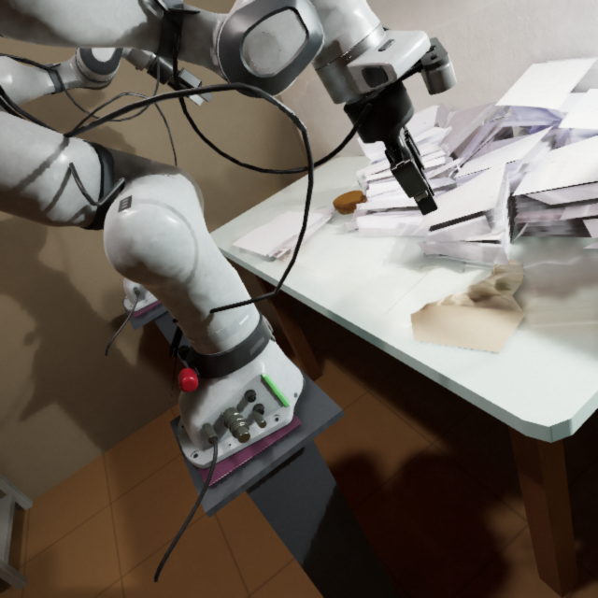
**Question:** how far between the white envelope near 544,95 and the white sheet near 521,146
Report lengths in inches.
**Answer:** Around 4.1 inches.

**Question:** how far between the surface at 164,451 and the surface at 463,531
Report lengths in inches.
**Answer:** Around 48.2 inches.

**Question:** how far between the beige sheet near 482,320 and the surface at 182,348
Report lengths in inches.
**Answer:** Around 18.5 inches.

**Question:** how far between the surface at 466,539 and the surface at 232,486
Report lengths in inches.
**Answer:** Around 32.9 inches.

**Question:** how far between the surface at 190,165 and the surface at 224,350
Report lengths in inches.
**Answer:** Around 54.1 inches.

